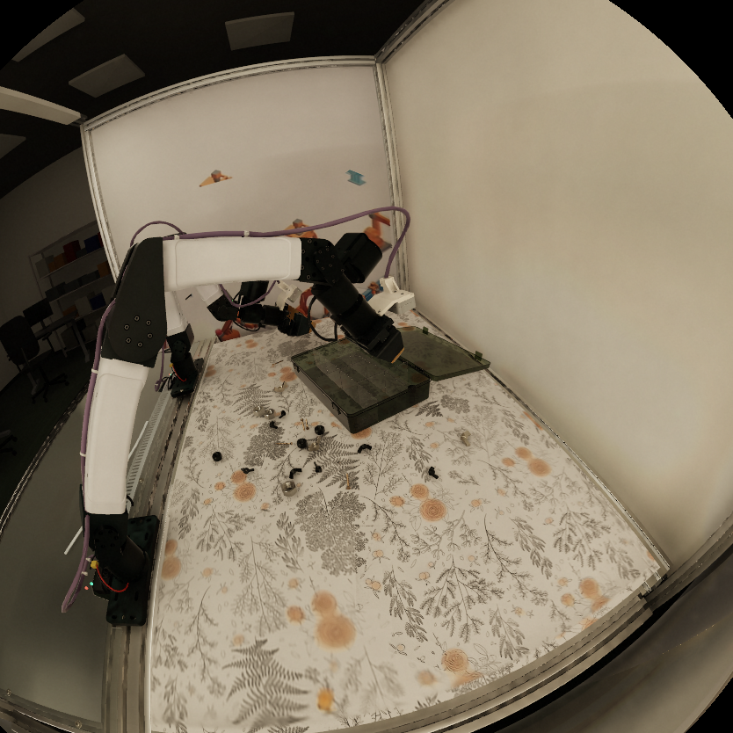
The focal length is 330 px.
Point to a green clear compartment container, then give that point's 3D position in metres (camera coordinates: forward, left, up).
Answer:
[366,385], at (0.667, 0.001, -0.038)

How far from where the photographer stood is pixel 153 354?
28.6cm

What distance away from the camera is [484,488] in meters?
0.461

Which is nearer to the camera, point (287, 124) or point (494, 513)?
point (494, 513)

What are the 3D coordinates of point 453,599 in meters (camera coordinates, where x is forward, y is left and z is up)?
(0.314, -0.110, -0.275)

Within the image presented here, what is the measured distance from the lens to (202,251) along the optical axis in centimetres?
31.1

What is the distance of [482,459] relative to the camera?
51.4cm

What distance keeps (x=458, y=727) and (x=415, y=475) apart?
1.280ft

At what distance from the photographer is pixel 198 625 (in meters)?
0.285

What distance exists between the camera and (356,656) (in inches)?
10.31

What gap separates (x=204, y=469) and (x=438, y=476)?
42.2 centimetres

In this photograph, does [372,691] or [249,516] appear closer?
[372,691]

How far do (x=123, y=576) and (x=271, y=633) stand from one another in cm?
23.4

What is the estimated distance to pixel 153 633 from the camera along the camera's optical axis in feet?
0.859

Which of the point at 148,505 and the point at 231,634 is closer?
the point at 231,634

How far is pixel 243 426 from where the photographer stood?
64.8 centimetres

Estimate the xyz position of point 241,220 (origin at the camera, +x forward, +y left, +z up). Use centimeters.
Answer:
(98.5, 41.3, 50.5)

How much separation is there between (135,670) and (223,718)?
14.4cm
